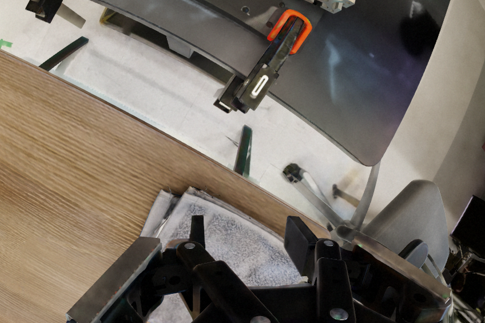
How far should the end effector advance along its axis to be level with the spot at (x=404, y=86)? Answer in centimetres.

Around 11.2 cm forward.

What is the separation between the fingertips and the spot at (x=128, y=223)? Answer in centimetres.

My estimate: 15.3 cm.

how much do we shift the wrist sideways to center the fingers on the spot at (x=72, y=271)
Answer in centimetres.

Estimate: 18.1 cm to the left.

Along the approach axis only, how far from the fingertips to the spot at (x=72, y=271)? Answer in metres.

Estimated 0.105 m.

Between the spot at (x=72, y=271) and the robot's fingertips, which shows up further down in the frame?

In the frame, the spot at (x=72, y=271) appears further down.

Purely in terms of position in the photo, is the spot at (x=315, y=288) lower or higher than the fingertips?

The spot at (x=315, y=288) is lower in the photo.

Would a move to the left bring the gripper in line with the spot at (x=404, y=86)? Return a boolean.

False

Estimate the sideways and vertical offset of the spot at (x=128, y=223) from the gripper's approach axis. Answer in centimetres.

To line the gripper up with the spot at (x=128, y=223) in its own frame, it should move 10.2 cm to the left and 4.2 cm down.

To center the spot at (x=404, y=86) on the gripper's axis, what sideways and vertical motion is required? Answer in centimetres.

It's 21.3 cm to the right and 11.7 cm up in the gripper's frame.

